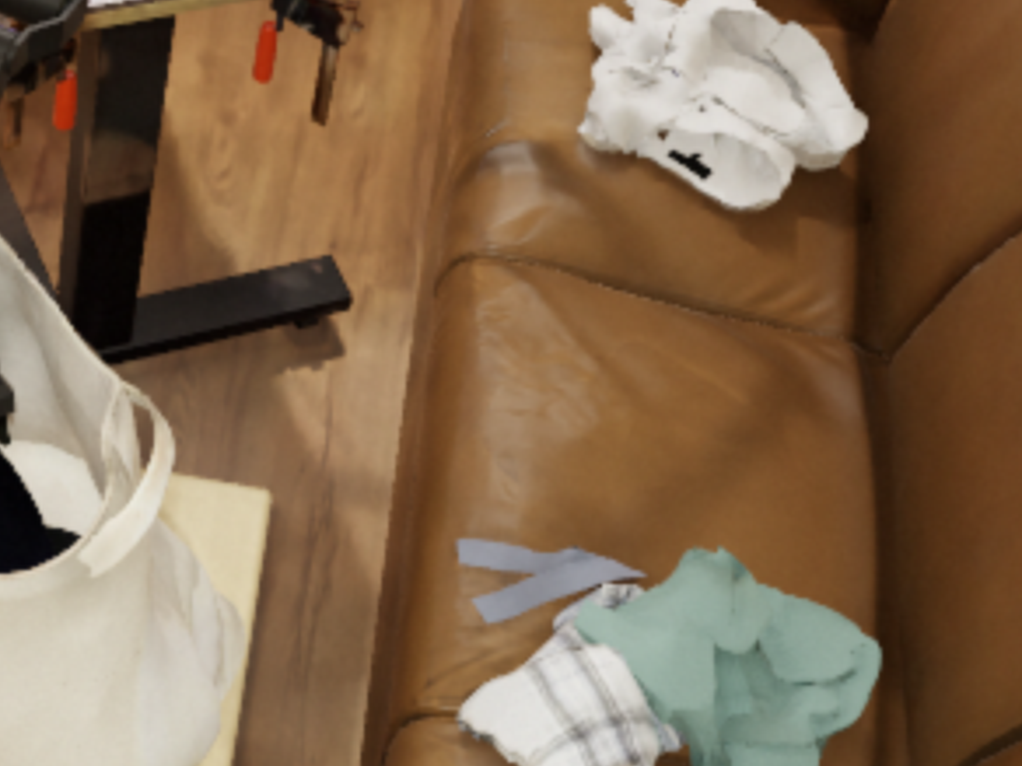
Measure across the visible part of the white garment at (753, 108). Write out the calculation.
Real span ≈ 34.1 cm
Edge pixels: (592, 34), (846, 151)
Span in the image = sqrt((846 - 592)^2 + (151 - 34)^2) = 280 px
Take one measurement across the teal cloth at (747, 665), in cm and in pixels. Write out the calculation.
Real span ≈ 23.6 cm
Edge pixels: (676, 573), (820, 758)
Span in the image = sqrt((820 - 676)^2 + (758 - 573)^2) = 234 px
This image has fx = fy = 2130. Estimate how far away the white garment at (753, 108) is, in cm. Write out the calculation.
Distance from the camera = focal length * real span / span in the image = 2130 * 34.1 / 280 = 259.4 cm
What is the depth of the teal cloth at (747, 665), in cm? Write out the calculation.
Distance from the camera = focal length * real span / span in the image = 2130 * 23.6 / 234 = 214.8 cm
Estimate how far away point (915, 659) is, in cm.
222.8
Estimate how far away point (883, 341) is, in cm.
253.6
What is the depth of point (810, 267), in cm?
255.8
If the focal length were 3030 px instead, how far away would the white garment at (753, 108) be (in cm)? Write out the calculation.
Distance from the camera = focal length * real span / span in the image = 3030 * 34.1 / 280 = 369.0 cm
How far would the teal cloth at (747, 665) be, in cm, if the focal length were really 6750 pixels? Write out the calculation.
Distance from the camera = focal length * real span / span in the image = 6750 * 23.6 / 234 = 680.8 cm
